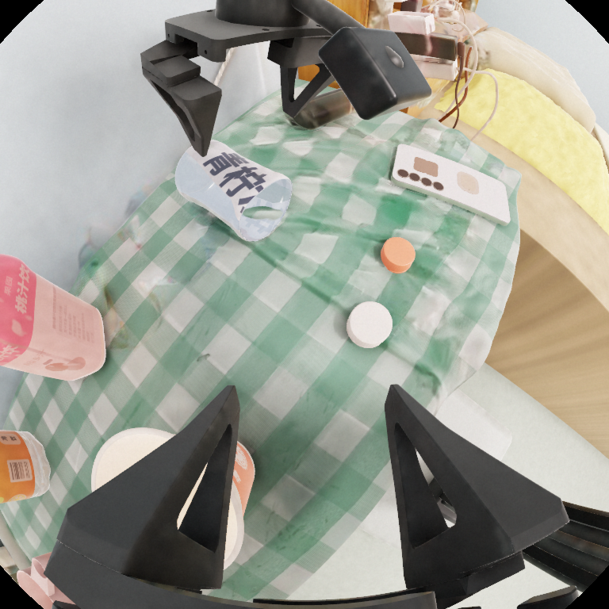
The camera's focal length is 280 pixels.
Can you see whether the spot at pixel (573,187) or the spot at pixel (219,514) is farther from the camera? the spot at pixel (573,187)
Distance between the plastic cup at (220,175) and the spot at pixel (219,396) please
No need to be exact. 20cm
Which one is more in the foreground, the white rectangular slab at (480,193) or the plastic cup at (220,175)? the plastic cup
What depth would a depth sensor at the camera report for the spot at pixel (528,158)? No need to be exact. 44cm
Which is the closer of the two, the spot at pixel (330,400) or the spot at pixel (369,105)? the spot at pixel (369,105)
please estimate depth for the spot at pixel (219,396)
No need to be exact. 9cm
